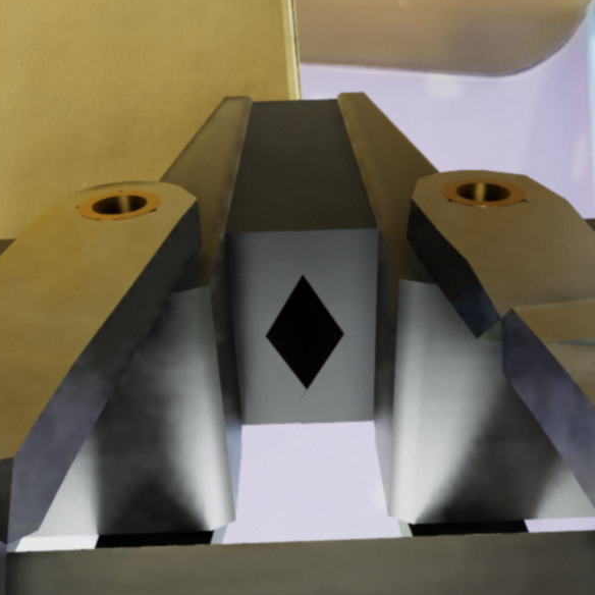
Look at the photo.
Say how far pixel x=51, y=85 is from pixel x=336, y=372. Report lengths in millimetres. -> 223 mm
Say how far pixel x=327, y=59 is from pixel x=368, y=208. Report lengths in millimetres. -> 433 mm
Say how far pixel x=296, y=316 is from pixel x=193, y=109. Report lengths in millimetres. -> 161 mm
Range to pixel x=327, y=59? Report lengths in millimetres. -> 464 mm
